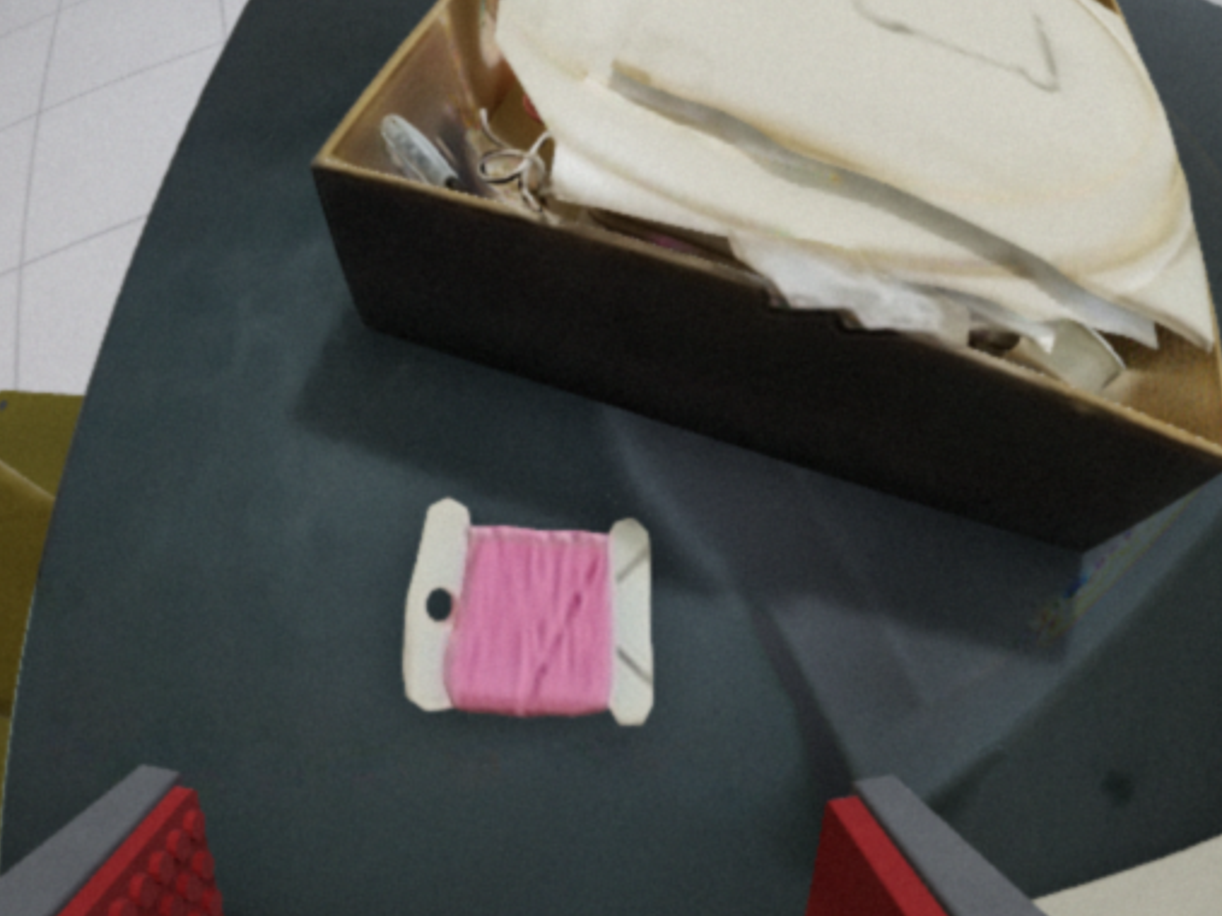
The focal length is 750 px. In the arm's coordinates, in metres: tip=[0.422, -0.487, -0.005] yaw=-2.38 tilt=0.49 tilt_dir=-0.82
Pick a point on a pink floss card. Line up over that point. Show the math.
Pink floss card: pixel (550, 594)
Where the gripper would land: (522, 829)
Gap right in the picture ≈ 0.005 m
Gap up in the picture ≈ 0.040 m
Picture right, in the arm's axes = (cos(yaw), sin(yaw)) = (cos(-2.38), sin(-2.38)) = (-0.724, -0.690)
Picture up, in the arm's axes = (-sin(yaw), cos(yaw)) = (0.690, -0.724)
Move = gap right · picture right + gap up · picture up = 0.005 · (-0.724, -0.690) + 0.040 · (0.690, -0.724) = (0.024, -0.032) m
Target = tip + move = (0.422, -0.487) + (0.024, -0.032) = (0.446, -0.519) m
Length of the move = √(0.024² + (-0.032)²) = 0.040 m
Lined up to begin with (within 0.02 m)? 0.040 ≥ 0.02, so no
